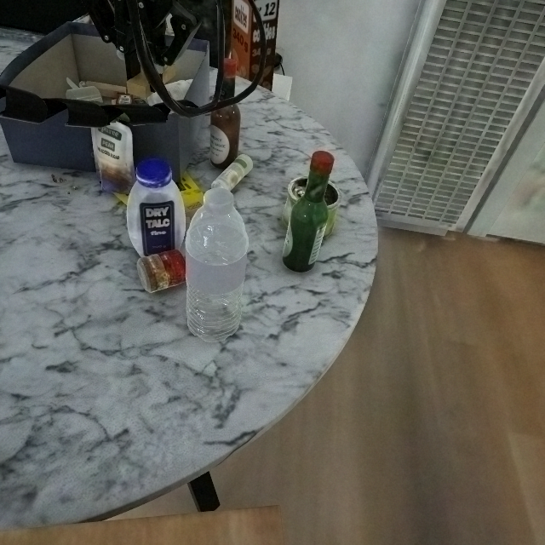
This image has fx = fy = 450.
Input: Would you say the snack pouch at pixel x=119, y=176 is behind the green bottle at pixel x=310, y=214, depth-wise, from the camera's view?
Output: yes
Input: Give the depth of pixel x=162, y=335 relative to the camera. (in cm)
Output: 53.2 centimeters
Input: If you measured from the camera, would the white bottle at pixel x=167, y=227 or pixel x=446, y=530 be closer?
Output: the white bottle at pixel x=167, y=227
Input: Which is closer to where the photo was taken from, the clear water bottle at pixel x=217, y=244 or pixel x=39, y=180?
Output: the clear water bottle at pixel x=217, y=244
